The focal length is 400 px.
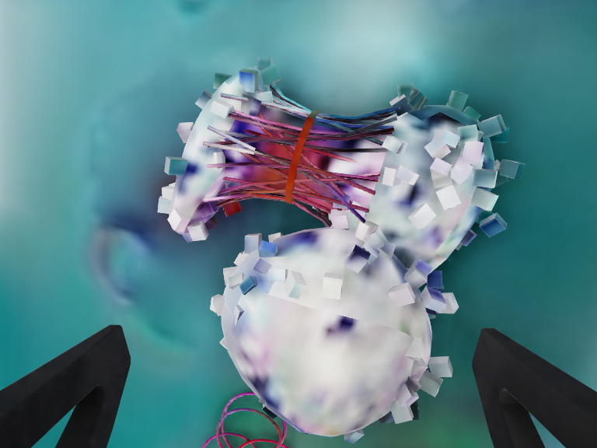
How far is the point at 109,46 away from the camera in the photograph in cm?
15.2

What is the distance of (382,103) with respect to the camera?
5.39 inches

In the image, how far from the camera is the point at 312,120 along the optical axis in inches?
4.46

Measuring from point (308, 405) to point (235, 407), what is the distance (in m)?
0.105

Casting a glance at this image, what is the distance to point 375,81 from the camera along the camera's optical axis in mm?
135

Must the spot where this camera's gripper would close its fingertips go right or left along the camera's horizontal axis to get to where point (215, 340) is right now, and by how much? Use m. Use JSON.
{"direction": "left", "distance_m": 0.037}

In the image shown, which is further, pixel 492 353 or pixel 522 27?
pixel 522 27

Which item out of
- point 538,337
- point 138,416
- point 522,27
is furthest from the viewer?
point 138,416

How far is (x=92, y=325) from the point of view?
192 mm

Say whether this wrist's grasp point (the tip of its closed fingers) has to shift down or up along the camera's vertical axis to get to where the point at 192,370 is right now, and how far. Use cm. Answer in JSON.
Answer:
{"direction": "down", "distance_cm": 3.6}

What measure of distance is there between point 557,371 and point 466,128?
0.058 metres

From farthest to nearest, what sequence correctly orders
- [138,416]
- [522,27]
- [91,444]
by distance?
[138,416] > [522,27] > [91,444]

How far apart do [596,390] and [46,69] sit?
0.243 m

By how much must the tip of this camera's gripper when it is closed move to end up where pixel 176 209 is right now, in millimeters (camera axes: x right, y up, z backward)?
(-36, 36, -11)

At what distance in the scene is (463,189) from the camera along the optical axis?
10.9cm

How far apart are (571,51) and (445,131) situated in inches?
2.28

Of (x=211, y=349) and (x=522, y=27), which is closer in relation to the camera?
(x=522, y=27)

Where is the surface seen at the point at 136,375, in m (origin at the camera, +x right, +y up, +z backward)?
(-0.078, -0.073, -0.195)

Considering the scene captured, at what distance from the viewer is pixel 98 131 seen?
0.163m

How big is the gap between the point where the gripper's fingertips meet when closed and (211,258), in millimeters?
72

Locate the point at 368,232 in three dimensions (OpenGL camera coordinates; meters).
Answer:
(0.019, -0.002, -0.108)

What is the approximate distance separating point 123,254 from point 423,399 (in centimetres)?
14.1

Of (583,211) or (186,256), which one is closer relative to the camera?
(583,211)

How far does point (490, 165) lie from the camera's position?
0.112m

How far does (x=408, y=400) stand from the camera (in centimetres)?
10.1

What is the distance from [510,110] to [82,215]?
0.172 meters

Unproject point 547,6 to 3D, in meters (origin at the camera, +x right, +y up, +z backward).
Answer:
(0.074, 0.064, -0.120)
